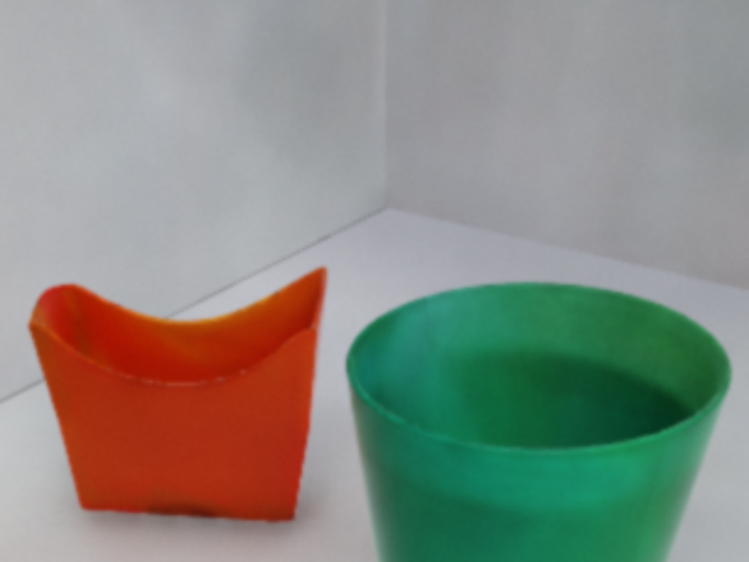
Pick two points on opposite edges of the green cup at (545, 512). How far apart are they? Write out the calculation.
True size ≈ 6.7 cm
Edge pixels: (358, 451), (670, 554)
Apparent size = √((670 − 358)² + (554 − 451)²) = 329 px
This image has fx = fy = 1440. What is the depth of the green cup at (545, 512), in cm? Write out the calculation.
Depth = focal length × true size / apparent size = 1440 × 6.7 / 329 = 29.3 cm
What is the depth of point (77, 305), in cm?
40.0
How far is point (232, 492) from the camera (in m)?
0.400
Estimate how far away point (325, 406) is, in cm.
46.6
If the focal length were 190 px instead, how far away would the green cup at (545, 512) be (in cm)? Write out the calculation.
Depth = focal length × true size / apparent size = 190 × 6.7 / 329 = 3.9 cm
